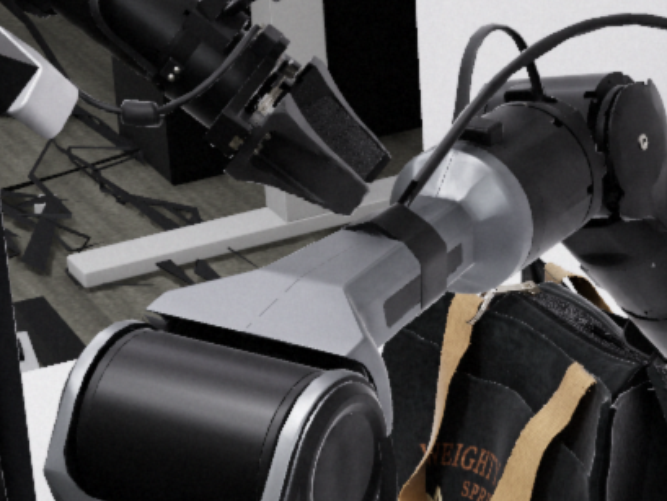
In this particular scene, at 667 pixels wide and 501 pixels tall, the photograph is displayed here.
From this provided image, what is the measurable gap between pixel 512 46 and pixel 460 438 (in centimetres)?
55.2

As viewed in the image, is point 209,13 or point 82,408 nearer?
point 82,408

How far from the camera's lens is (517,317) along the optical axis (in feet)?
5.24

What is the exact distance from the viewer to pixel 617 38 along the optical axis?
2.13m

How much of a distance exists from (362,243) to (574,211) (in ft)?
0.38

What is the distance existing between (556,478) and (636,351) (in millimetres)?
260

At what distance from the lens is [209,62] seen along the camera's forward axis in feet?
5.26

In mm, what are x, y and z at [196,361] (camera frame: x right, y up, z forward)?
(-44, -36, 921)

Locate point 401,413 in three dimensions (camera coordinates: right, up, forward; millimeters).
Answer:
(40, -95, 1653)

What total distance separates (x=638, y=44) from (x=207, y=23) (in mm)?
620

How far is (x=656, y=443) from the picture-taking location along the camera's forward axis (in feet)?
5.00

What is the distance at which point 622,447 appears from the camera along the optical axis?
148.9cm

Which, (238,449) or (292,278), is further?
(292,278)

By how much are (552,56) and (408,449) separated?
21.63 inches

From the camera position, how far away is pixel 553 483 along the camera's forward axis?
4.966 feet

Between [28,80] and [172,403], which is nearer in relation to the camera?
[172,403]

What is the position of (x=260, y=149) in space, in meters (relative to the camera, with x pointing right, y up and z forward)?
(-0.041, 0.057, 1.597)

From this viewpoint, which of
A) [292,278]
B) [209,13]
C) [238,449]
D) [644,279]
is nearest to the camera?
[238,449]

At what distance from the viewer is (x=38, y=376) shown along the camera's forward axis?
6.461ft

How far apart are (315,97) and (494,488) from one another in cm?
25.9

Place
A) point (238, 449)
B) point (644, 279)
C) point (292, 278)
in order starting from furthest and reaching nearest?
1. point (644, 279)
2. point (292, 278)
3. point (238, 449)

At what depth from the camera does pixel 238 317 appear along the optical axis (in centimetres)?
94.2

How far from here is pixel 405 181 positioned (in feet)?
3.44
